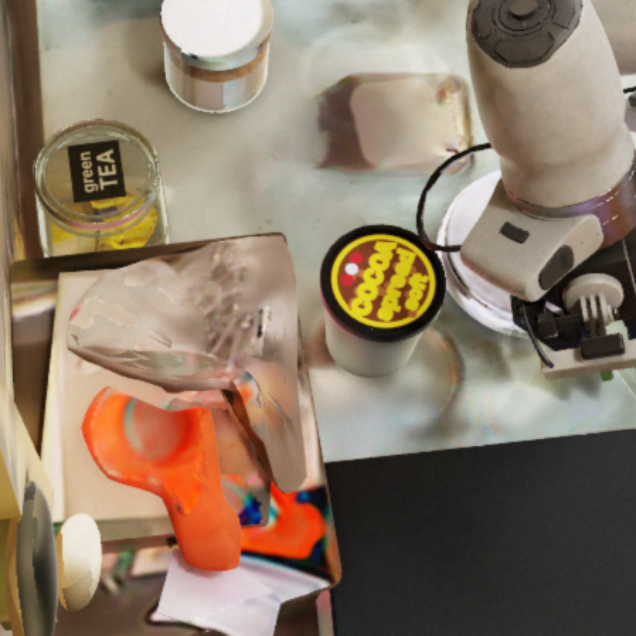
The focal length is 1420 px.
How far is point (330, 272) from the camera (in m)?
1.084
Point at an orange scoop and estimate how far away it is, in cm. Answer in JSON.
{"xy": [177, 473], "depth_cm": 95.4}
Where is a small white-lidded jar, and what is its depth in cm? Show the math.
Location: (180, 75)
Opposite edges: (167, 78), (266, 76)
Span in pixels = √((266 - 167)² + (78 - 76)²) = 99 px
Physical span ≈ 8.8 cm
Distance = focal length · physical span / span in pixels = 1420 · 8.8 / 99 = 126.2 cm
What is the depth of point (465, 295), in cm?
117.0
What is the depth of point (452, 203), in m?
1.212
